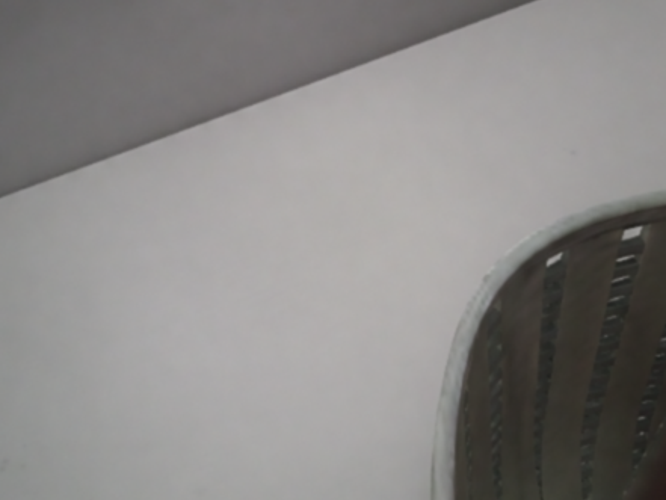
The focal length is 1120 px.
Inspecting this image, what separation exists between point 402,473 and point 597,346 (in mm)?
67

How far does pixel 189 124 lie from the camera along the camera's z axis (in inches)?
11.43

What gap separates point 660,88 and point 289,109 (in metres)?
0.099

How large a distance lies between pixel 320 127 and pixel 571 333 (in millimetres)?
126

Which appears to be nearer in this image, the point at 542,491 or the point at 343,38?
the point at 542,491

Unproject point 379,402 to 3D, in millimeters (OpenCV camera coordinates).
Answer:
(10, 33, 244)

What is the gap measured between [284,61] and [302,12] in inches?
0.61

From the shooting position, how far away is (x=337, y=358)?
25.0 centimetres

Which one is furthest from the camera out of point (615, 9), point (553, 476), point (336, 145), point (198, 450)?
point (615, 9)

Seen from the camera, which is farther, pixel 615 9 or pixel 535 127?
pixel 615 9

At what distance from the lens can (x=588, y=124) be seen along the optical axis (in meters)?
0.288

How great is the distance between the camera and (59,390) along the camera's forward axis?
0.246 meters

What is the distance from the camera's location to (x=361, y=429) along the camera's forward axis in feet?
0.789

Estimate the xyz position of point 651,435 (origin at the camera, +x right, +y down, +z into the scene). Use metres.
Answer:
(0.060, 0.035, 0.211)

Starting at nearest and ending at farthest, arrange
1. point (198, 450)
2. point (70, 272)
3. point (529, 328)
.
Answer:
point (529, 328), point (198, 450), point (70, 272)

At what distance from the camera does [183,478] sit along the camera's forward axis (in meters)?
0.235

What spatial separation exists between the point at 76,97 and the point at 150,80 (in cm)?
1.8

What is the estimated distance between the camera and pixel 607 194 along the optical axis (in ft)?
0.904

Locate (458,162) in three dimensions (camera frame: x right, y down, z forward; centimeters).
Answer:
(3.2, -2.2, 28.1)

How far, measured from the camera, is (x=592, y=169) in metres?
0.280

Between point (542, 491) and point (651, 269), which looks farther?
point (542, 491)

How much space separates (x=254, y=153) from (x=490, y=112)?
6.2cm

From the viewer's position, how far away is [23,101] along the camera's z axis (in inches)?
10.12
